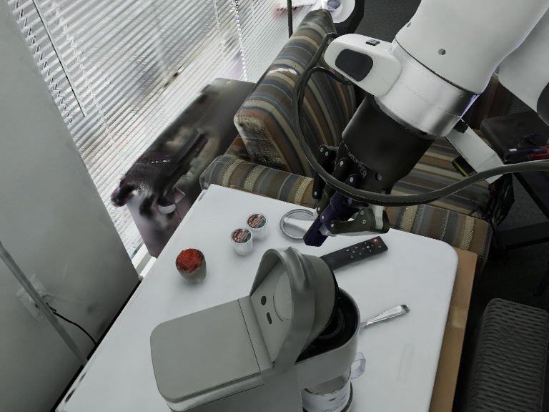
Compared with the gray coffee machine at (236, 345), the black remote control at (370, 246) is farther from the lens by 0.43 meters.
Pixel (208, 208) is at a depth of 1.19 meters.
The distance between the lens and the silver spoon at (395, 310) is 0.96 meters.
